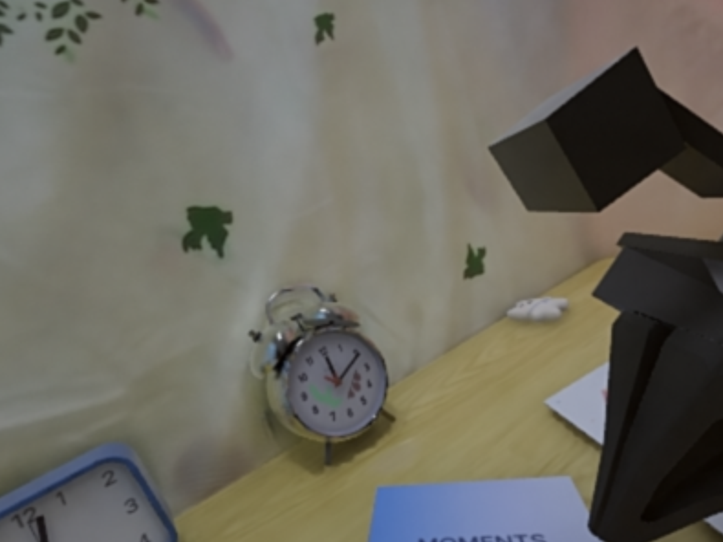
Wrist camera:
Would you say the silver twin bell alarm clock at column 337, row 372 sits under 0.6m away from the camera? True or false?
True
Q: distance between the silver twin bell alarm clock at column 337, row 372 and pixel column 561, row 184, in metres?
0.301m
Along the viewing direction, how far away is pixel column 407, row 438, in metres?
0.354m
